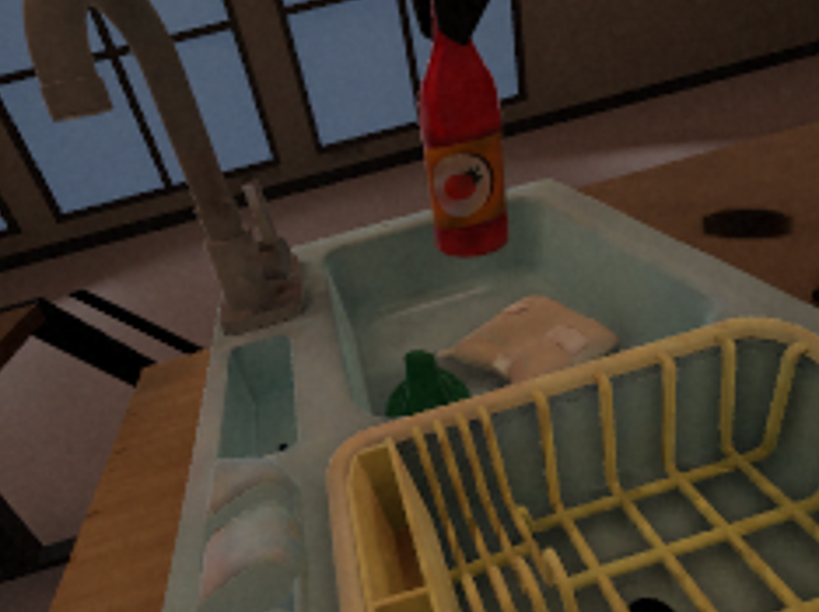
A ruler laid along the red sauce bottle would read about 83 mm.
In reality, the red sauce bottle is 30 mm wide.
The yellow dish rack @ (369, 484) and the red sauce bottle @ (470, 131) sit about 137 mm from each other.
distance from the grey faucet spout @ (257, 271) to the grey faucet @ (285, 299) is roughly 24 mm
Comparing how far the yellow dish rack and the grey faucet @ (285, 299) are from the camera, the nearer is the yellow dish rack.
